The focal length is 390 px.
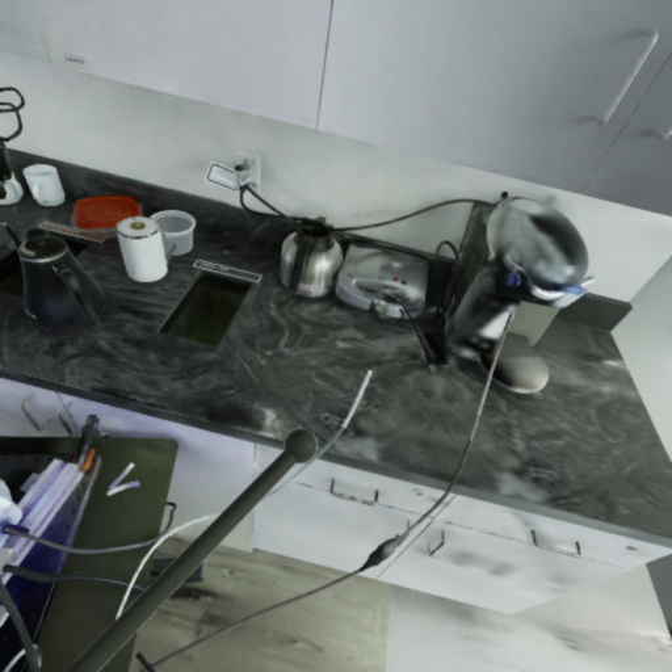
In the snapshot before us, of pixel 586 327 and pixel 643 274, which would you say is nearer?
pixel 643 274

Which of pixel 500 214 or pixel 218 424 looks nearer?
pixel 218 424

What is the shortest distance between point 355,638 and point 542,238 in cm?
130.1

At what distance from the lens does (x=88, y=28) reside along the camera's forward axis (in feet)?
1.90

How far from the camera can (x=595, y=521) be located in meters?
0.73

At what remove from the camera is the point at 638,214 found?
936mm

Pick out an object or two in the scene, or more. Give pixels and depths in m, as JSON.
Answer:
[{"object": "white mug", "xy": [45, 181], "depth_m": 1.074}, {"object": "sandwich grill", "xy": [382, 271], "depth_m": 1.008}, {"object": "white cabinet", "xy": [490, 571], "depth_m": 1.036}, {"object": "silver metal container", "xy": [305, 268], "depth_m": 0.958}, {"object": "black kettle", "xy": [59, 294], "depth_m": 0.782}]

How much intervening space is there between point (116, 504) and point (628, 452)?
106.1cm

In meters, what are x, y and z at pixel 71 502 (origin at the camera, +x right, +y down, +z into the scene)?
(-0.480, 0.301, 0.706)

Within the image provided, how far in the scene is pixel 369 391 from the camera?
851 millimetres

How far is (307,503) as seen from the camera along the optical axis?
950mm

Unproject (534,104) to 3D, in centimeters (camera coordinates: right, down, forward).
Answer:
(27.9, -32.5, 54.6)

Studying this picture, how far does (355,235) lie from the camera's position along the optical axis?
1106 millimetres

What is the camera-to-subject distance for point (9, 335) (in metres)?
0.80

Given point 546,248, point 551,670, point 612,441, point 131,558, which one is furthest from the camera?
point 551,670

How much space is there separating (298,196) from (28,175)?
735 millimetres

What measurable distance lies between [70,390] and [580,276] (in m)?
1.03

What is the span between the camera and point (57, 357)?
782 mm
